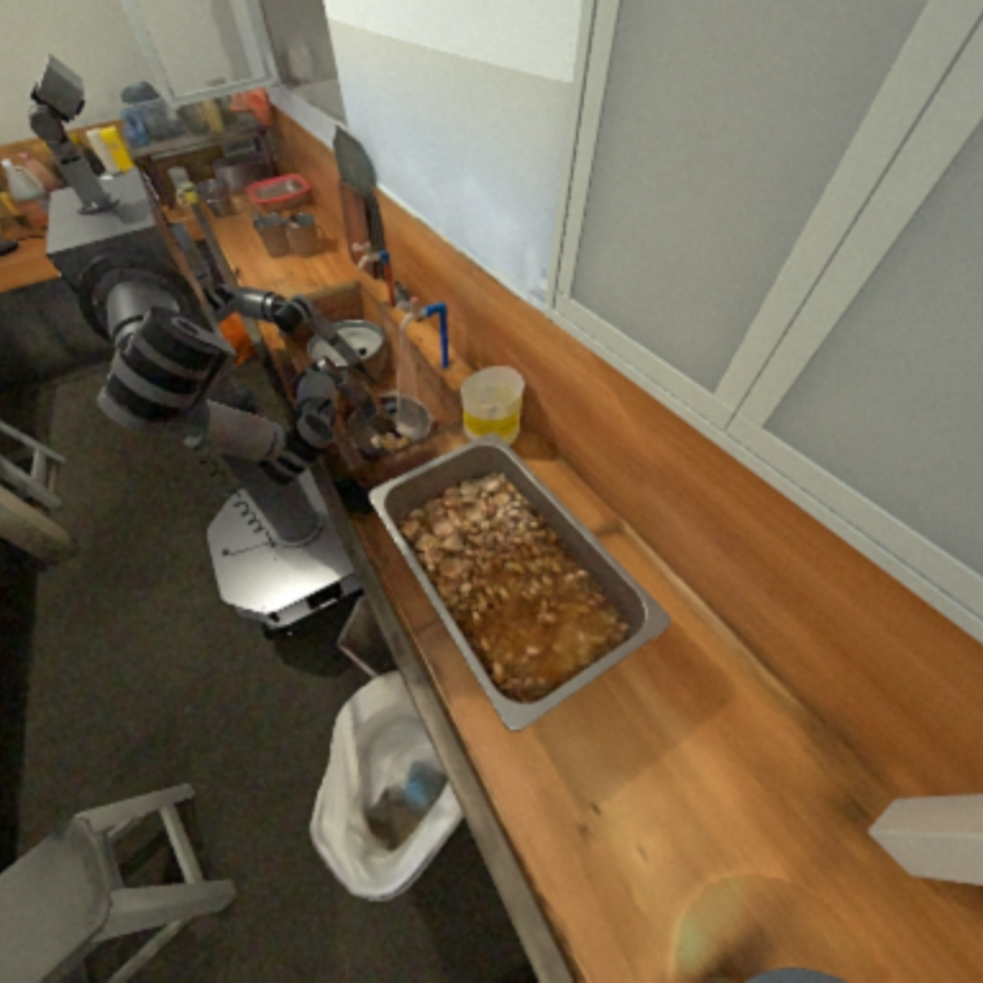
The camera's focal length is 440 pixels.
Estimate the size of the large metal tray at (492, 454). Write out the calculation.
True size ≈ 53.0 cm
Opposite edges: (454, 450), (592, 680)
Size in the image = √((592 − 454)² + (680 − 450)²) = 268 px
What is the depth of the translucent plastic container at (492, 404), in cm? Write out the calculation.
True size ≈ 14.3 cm
Opposite edges: (463, 402), (522, 406)
Size in the image = √((522 − 463)² + (406 − 402)²) = 59 px
Depth = focal length × true size / size in the image = 440 × 14.3 / 59 = 106.6 cm
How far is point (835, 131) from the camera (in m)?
0.416
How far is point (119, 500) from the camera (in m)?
2.242
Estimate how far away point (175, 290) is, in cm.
74.1
